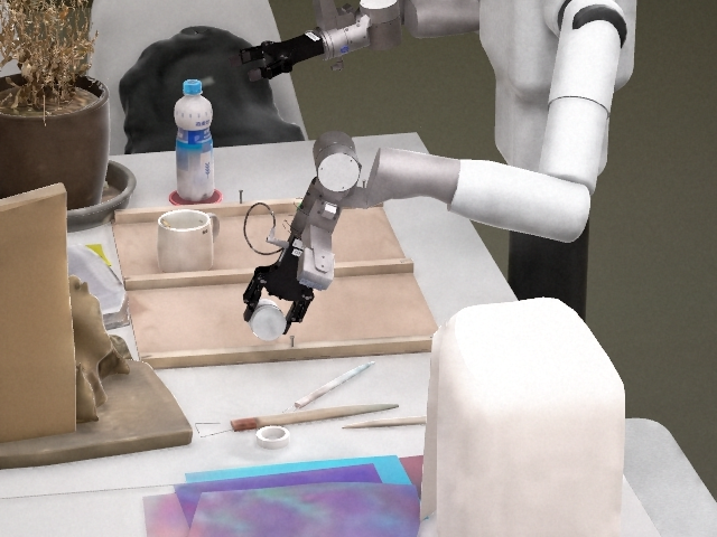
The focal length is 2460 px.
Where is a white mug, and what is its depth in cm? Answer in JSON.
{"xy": [191, 254], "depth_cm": 384.4}
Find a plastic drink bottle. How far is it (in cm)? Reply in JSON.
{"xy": [196, 162], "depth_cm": 411.1}
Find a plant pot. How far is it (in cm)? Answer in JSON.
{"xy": [54, 129], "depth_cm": 396.4}
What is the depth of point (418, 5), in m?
4.193
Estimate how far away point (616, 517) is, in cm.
299.6
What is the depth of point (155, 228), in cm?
403.7
